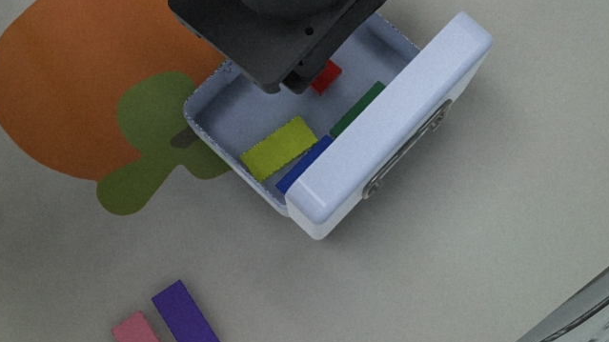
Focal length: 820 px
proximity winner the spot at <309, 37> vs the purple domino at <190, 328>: spot at <309, 37>
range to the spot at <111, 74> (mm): 525
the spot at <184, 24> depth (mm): 369
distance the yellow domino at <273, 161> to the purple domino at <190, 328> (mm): 110
